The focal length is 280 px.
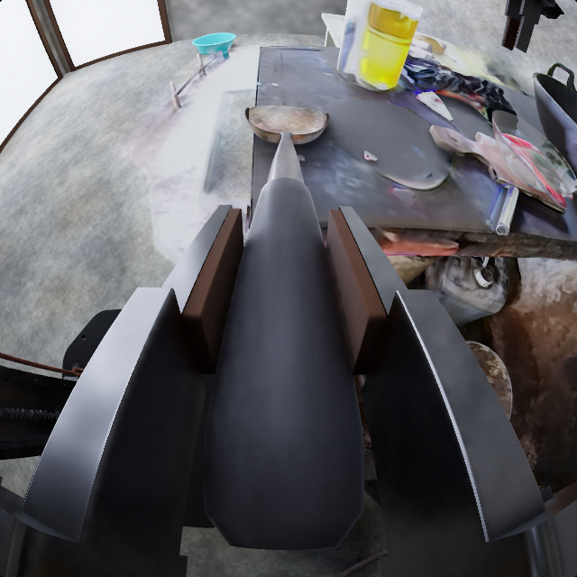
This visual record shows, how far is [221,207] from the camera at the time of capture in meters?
0.076

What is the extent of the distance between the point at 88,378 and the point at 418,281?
1124mm

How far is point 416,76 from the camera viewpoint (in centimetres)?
35.3

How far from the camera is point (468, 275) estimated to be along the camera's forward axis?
0.734 m

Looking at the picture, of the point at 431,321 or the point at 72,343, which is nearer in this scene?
the point at 431,321

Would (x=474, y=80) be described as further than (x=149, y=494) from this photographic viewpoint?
Yes

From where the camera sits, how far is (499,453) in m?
0.017

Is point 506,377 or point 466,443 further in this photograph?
point 506,377

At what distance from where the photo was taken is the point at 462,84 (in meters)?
0.344

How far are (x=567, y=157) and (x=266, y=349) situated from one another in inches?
22.59

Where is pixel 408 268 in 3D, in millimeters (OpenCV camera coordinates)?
(361, -61, 787)

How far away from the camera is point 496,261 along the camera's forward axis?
2.496 ft

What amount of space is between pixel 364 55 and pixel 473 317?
901mm

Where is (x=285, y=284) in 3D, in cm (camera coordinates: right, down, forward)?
(-0.1, -0.1, 5.8)

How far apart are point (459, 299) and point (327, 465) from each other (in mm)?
911

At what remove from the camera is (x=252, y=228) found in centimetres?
8.5

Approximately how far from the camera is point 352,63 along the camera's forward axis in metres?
0.330
